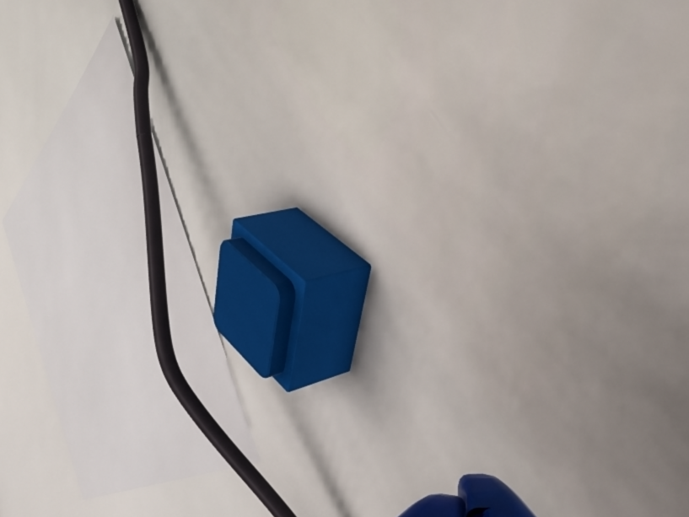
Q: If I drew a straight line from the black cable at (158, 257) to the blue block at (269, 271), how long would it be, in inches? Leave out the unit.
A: 2.1
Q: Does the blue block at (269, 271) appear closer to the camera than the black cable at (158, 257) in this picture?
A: yes
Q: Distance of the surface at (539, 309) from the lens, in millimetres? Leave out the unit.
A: 150
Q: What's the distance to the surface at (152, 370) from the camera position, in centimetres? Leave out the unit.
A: 30.9
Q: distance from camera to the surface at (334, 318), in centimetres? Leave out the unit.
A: 18.9
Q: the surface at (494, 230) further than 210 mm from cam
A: no
